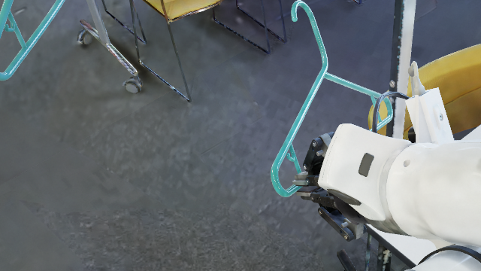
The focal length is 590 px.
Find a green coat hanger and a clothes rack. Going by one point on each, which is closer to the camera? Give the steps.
Green coat hanger: at (301, 115), depth ≈ 78.8 cm
Clothes rack: at (399, 43), depth ≈ 99.7 cm
Comparison: 78.8 < 99.7
Closer: green coat hanger
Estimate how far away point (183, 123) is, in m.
2.581
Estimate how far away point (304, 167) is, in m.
0.698
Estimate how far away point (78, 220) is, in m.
2.273
